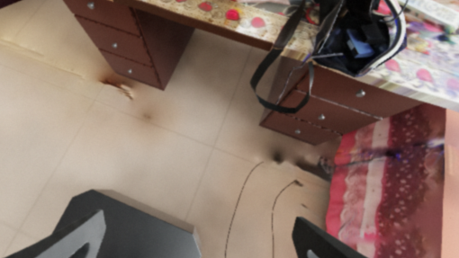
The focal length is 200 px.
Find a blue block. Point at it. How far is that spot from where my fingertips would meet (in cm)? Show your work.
Where the fingertips would meet: pixel (199, 222), depth ≈ 10.5 cm
Blue block: pixel (356, 51), depth ≈ 45.9 cm
Ahead = object depth − fingertip depth = 45.9 − 10.5 = 35.4 cm
Right of the fingertips ≈ 35.9 cm
Down from the fingertips ≈ -22.8 cm
Distance = √(ahead² + right² + down²) = √(35.4² + 35.9² + (-22.8)²) = 55.3 cm
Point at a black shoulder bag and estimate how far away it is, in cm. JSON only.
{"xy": [330, 2], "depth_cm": 50.7}
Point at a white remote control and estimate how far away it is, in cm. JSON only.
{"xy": [428, 7], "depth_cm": 51.7}
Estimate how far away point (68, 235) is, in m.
0.077
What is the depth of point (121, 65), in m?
1.152
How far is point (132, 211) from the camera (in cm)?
85.1
